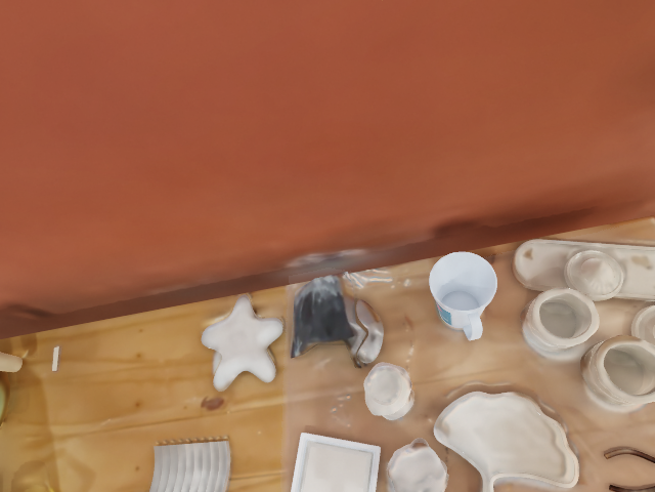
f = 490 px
does the camera sit more than 0.4 m from the white starfish ornament at [247, 337]
yes
If I'm looking through this camera, how far away is the off-white fan-shaped dish at [524, 442]? (Unit: meters)
around 0.63 m
What is the distance between the camera and the off-white hourglass-shaped vase at [395, 395]? (Unit: meters)
around 0.60 m
Guess how far the small round off-white dish at [590, 276] is from the lens. (Unit: meters)
around 0.68 m
What's the camera's distance to the spot at pixel [577, 253]? (Unit: meters)
around 0.70 m
